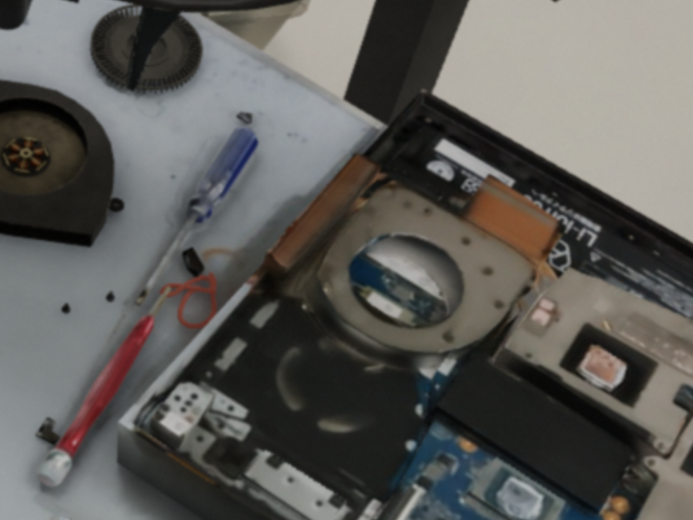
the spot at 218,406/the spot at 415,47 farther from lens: The spot at 415,47.
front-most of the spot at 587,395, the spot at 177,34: The spot at 587,395.
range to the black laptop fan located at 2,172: 728 millimeters.
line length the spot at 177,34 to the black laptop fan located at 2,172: 130 millimeters.
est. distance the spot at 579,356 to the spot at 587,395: 20 millimeters.
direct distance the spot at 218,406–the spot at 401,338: 90 millimeters.
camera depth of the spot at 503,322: 717 millimeters.
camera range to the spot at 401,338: 682 millimeters.
